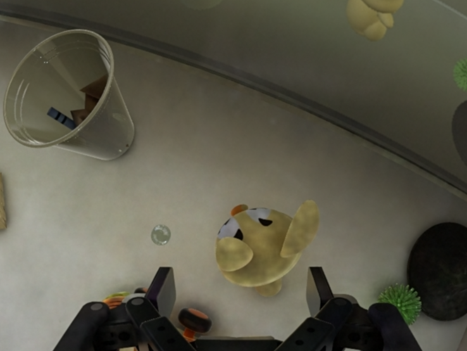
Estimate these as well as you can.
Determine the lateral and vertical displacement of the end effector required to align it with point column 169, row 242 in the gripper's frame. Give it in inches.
2.6 in left, 0.7 in down

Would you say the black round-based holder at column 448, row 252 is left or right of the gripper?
right

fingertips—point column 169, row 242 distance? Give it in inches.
roughly 4.6 in

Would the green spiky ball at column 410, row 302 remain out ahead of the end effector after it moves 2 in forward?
no

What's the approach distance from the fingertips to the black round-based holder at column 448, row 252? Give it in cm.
roughly 6.9 cm

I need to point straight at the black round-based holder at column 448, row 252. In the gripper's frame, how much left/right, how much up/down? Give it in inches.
7.3 in right, 0.8 in down

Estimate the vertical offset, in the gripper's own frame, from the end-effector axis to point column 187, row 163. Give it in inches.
1.8 in up

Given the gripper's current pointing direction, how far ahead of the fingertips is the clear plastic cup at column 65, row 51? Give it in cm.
roughly 7.1 cm

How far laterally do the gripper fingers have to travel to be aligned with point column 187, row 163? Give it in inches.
2.0 in left

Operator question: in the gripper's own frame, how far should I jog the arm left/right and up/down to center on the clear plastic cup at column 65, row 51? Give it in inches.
5.5 in left, 5.9 in up

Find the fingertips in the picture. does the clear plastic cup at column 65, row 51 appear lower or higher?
higher

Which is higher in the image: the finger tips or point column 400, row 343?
the finger tips

